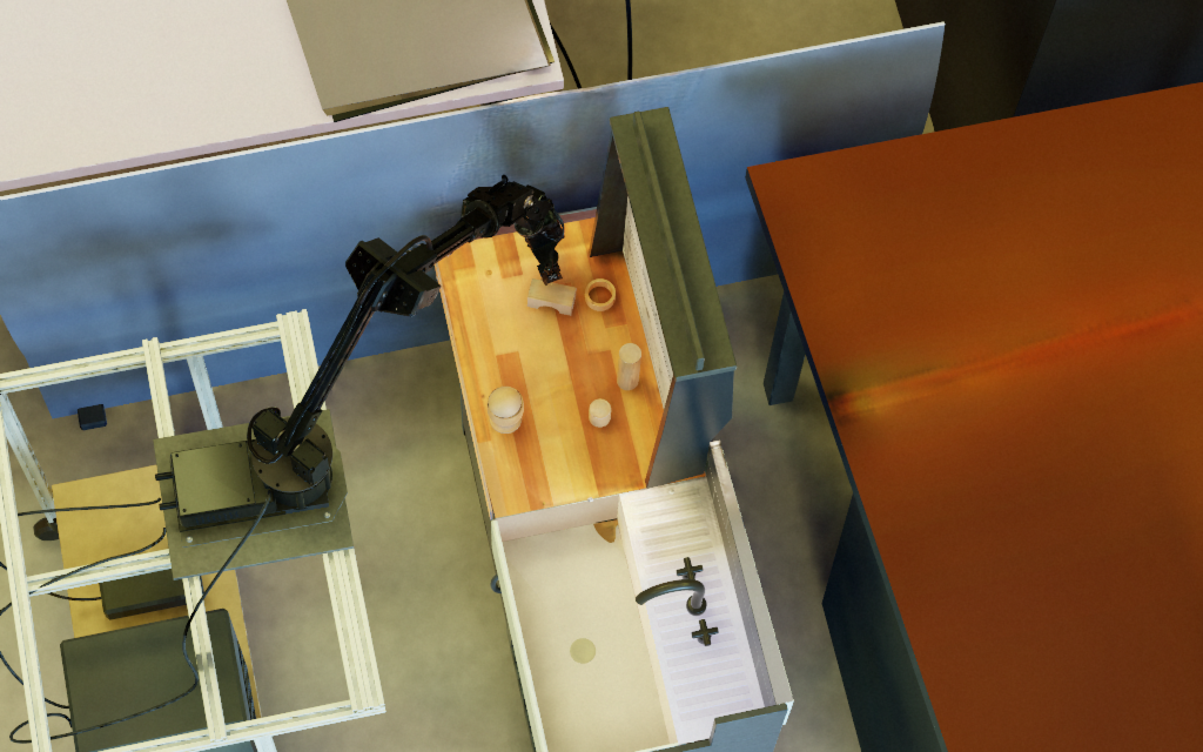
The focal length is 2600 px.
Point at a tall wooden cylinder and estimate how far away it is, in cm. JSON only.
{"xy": [629, 371], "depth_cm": 335.8}
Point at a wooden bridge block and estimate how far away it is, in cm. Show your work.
Position in the image: (549, 297)
Opposite edges: (528, 292), (574, 301)
Apparent size = sqrt((574 - 528)^2 + (301 - 292)^2) = 47 px
Real size: about 6.1 cm
Distance = focal length * real size / apparent size = 2600 * 6.1 / 47 = 337.4 cm
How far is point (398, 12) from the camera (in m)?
3.422
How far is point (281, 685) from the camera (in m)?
3.803
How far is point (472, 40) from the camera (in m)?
3.409
